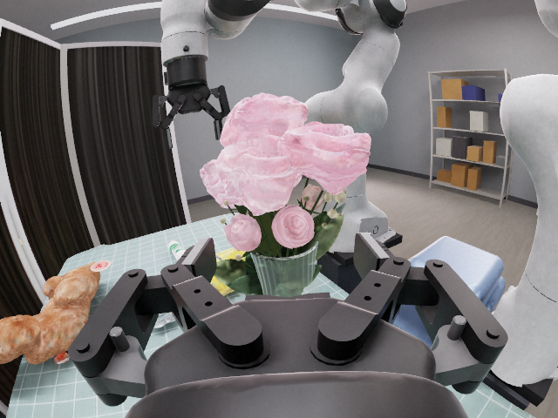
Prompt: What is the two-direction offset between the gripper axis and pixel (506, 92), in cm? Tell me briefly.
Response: You'd move 25.9 cm to the right and 14.4 cm up.

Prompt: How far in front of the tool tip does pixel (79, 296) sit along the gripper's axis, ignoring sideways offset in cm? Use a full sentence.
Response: In the pointing direction, the distance still to close between the jaws and pixel (79, 296) is 14.6 cm.

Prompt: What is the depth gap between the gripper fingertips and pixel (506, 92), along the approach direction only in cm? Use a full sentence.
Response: Ignoring sideways offset, pixel (506, 92) is ahead of the fingertips along the approach axis by 7.1 cm.

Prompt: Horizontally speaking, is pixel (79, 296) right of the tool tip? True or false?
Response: False

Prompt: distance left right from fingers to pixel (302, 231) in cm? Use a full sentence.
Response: Seen from the wrist camera, pixel (302, 231) is offset from the fingertips by 1.2 cm to the right.

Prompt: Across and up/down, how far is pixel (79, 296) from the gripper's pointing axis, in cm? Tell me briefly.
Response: Go 37.6 cm to the left and 18.7 cm down.

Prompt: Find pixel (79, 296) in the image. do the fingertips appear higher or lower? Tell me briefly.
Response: In the image, the fingertips appear higher than pixel (79, 296).

